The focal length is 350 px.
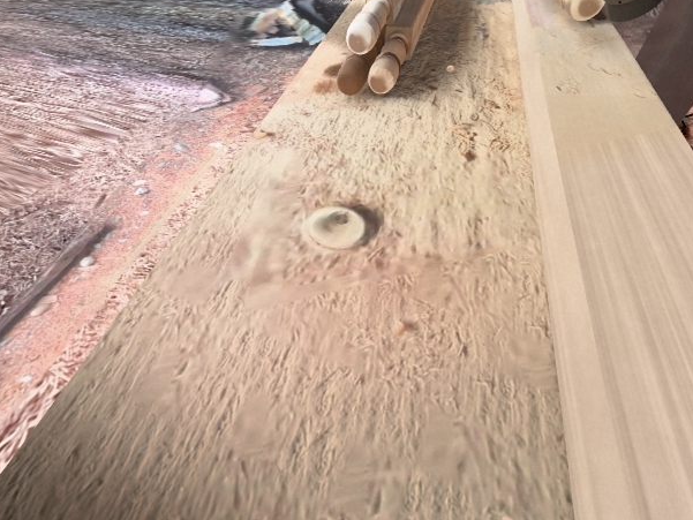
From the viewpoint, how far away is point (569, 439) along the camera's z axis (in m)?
0.328

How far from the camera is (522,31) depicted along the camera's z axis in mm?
890

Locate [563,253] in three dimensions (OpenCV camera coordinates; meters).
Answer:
(0.253, -0.008, 0.413)

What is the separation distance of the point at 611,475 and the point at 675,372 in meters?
0.105

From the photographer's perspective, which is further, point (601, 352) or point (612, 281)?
point (612, 281)

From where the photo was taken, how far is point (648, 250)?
0.374 meters

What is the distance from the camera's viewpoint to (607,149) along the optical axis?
493 millimetres

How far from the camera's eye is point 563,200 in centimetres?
44.0

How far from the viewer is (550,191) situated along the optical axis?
491mm

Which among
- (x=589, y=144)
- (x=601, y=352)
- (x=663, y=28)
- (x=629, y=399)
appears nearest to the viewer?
(x=629, y=399)

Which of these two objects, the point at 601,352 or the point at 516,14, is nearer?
the point at 601,352

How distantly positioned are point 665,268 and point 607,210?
90 millimetres

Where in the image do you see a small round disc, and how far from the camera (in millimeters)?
[330, 228], 524 millimeters

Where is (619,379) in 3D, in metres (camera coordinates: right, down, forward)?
(0.224, 0.098, 0.289)

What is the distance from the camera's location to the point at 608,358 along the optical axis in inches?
11.87

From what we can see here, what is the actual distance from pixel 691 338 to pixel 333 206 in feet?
1.423

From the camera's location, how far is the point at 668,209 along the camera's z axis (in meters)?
0.412

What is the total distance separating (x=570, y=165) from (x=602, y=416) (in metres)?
0.331
